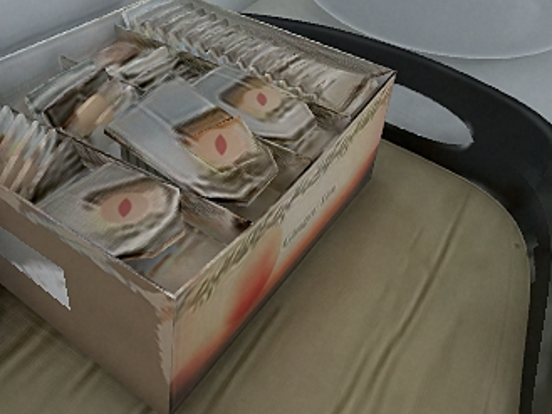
In this image, the depth of the spot at <307, 289> is roughly 25 centimeters.
Looking through the camera, the tea bag at <197, 153> is about 21 centimeters away.
The distance from the camera to the spot at <130, 292> is 17 centimeters.
Looking at the spot at <314, 406> and the spot at <468, 163>, the camera sits closer to the spot at <314, 406>.
From the viewpoint of this photo, the spot at <551, 222> is 28 centimeters away.
Judging by eye, the spot at <522, 108> is 31 centimeters from the camera.
